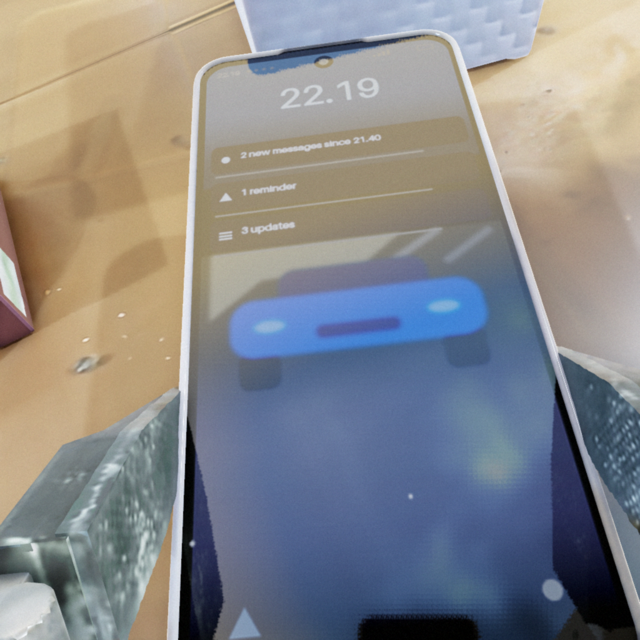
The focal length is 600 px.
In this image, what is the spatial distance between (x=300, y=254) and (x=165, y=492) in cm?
6.3

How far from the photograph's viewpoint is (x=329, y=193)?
0.501ft

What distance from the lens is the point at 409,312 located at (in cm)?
13.2

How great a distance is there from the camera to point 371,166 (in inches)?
6.15

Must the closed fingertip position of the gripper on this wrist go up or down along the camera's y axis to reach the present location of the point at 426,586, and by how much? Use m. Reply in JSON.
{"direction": "down", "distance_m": 0.034}

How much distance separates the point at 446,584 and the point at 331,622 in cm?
2.1

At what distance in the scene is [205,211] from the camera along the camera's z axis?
0.504 feet

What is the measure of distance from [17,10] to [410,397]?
32.6cm

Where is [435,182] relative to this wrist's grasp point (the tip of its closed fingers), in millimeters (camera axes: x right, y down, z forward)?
(19, -46, 11)

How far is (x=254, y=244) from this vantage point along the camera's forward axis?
147 millimetres

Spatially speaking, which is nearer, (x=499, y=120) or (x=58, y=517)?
(x=58, y=517)

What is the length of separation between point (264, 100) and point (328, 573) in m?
0.129

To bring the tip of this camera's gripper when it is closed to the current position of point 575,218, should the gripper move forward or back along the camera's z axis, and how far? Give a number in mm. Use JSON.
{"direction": "forward", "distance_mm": 66}

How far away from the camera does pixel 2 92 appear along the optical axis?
28.5 centimetres

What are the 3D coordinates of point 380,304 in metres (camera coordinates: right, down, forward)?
(0.014, -0.004, 0.134)

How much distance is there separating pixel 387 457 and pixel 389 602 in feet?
0.083

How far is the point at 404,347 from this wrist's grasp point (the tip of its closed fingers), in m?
0.015

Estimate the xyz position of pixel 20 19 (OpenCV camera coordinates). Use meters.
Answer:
(-0.158, -0.159, 0.318)

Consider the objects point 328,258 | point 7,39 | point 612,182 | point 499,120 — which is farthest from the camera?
point 7,39

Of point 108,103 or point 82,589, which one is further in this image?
point 108,103

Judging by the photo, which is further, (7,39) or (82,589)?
(7,39)

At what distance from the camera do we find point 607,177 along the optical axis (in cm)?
21.4

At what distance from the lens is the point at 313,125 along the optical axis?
166 mm

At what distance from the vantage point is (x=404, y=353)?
12.7cm

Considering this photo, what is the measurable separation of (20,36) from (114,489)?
0.306m

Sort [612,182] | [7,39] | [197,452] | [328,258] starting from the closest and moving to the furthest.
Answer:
[197,452] → [328,258] → [612,182] → [7,39]

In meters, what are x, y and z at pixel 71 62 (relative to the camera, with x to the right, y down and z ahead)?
(-0.120, -0.125, 0.291)
